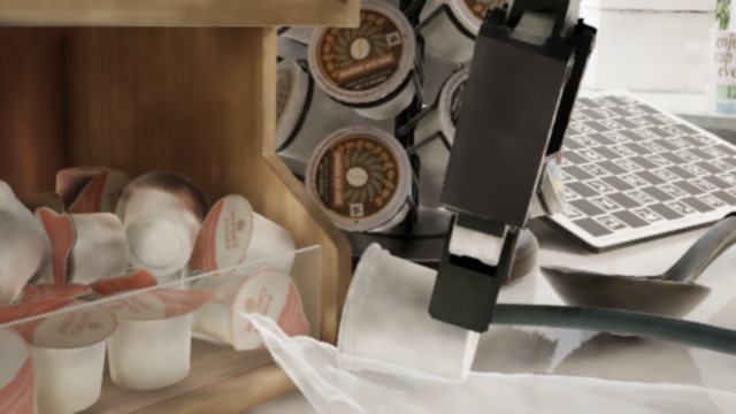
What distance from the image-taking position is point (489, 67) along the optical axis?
0.277 metres

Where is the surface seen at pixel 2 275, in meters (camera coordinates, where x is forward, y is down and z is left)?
(0.319, 0.022, 0.116)

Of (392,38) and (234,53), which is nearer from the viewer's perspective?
(234,53)

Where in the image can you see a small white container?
[423,342]

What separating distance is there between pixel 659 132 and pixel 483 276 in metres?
0.518

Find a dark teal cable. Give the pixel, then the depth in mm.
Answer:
(515, 315), 398 mm

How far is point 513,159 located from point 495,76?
0.025 meters

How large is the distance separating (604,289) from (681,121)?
50.0cm

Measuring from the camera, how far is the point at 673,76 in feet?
5.580

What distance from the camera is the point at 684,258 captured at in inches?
19.27

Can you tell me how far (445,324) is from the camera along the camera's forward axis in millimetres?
352

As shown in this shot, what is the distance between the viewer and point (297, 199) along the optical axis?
379 millimetres

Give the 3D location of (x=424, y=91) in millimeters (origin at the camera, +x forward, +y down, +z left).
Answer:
(570, -66, -32)

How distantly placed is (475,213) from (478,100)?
0.036m

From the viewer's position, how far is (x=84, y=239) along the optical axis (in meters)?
0.348

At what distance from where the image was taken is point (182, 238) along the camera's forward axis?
0.368 m

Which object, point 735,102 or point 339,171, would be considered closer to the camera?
point 339,171

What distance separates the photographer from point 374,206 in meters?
0.460

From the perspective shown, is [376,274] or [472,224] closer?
[472,224]
